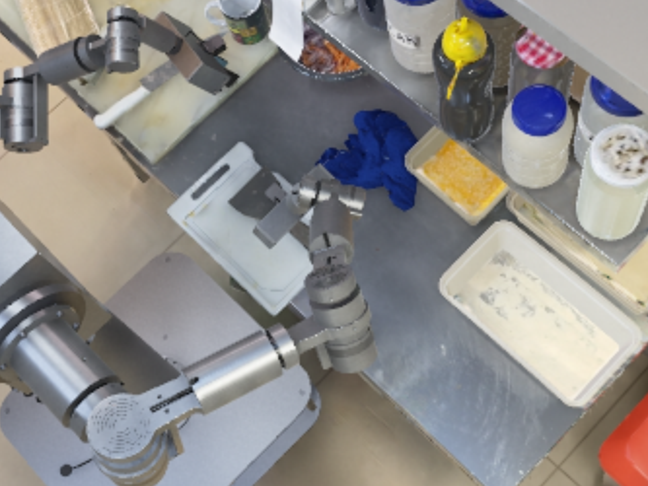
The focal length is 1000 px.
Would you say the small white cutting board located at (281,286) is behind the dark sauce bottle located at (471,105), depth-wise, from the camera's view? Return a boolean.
true

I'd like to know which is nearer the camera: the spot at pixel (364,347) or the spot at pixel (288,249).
The spot at pixel (364,347) is in front.

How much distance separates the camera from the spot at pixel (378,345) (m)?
Its depth is about 1.75m.

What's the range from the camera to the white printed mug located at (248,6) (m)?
About 2.00m.

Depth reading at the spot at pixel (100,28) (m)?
Close to 2.05m.

